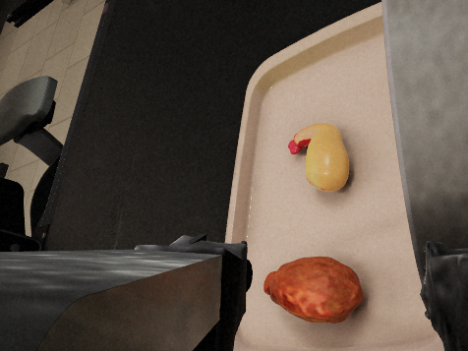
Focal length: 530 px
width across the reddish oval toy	32 mm
